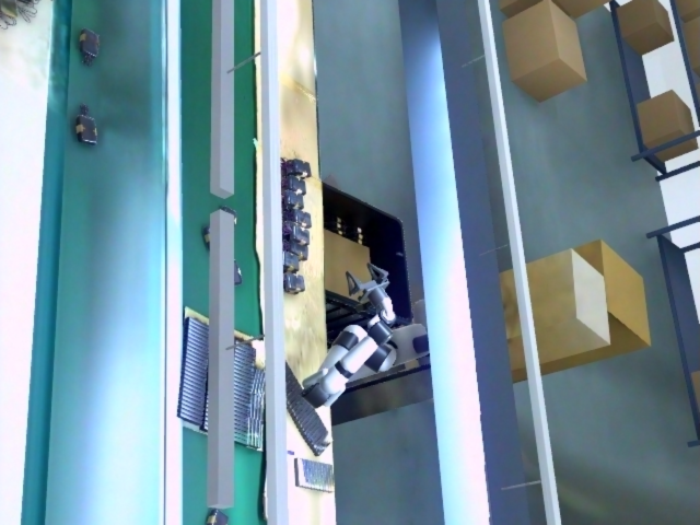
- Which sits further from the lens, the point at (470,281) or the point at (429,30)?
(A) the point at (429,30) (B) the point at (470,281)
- A
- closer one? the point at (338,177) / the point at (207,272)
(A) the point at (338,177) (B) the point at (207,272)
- B
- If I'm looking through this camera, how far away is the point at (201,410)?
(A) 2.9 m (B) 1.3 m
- A
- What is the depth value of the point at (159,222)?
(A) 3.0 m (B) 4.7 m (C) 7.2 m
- A
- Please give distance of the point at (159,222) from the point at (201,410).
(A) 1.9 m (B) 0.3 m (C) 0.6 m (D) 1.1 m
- C
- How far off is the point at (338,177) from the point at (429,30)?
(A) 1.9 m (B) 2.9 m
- A
